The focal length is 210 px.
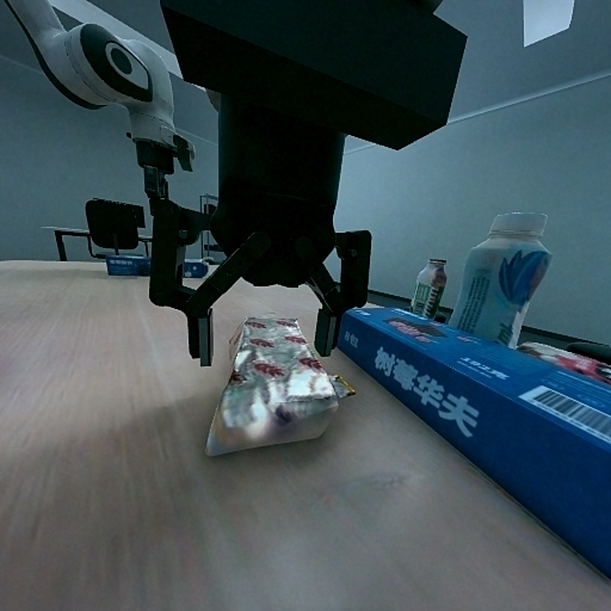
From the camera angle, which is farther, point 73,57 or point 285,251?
point 73,57

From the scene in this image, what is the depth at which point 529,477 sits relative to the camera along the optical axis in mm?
104

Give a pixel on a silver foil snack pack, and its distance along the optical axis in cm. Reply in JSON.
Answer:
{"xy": [284, 399], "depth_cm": 12.3}

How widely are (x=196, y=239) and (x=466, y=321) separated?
28.2 centimetres

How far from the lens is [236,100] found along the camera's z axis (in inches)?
3.79

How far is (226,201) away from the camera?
12.0cm

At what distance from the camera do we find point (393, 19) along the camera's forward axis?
0.202ft

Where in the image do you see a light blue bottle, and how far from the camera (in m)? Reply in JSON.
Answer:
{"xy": [517, 261], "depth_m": 0.202}

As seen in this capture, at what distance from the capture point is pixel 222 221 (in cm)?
12.1

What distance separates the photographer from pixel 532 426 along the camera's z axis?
0.103m

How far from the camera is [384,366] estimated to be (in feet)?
0.614

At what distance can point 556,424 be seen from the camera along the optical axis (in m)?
0.096

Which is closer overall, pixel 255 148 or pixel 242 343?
pixel 255 148

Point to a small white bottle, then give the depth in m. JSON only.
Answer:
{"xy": [424, 294], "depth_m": 0.329}

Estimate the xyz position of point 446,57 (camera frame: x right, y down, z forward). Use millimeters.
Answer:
(48, -83, 70)

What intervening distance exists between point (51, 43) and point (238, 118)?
640 millimetres

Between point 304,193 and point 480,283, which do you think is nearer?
point 304,193

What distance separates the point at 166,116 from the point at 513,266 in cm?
72.0

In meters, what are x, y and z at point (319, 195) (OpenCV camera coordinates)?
(0.007, -0.060, 0.112)
